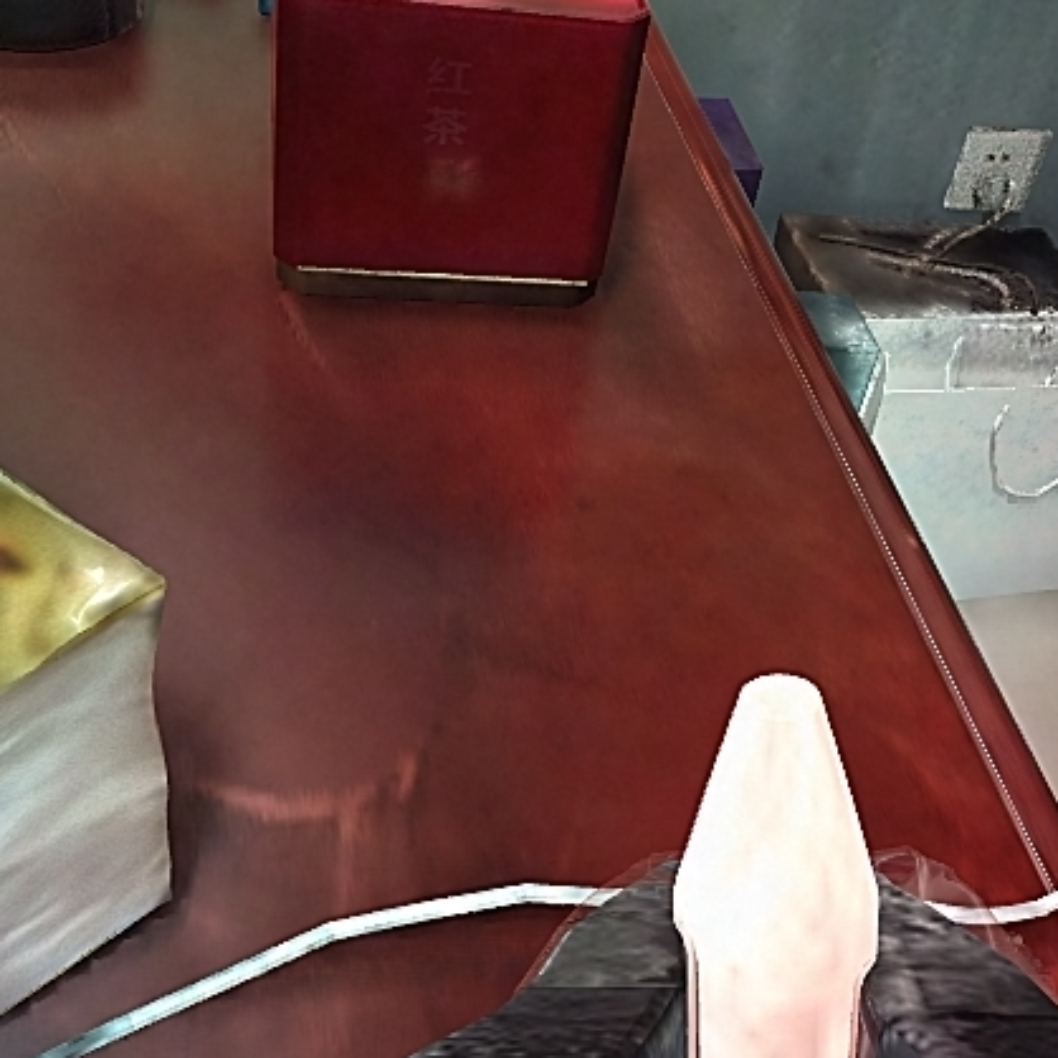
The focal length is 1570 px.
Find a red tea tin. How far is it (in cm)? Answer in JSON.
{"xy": [365, 282], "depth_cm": 45.0}
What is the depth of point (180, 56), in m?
0.54
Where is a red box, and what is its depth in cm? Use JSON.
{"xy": [461, 145], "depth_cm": 42.5}
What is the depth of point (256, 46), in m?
0.56
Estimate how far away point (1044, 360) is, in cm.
141.8
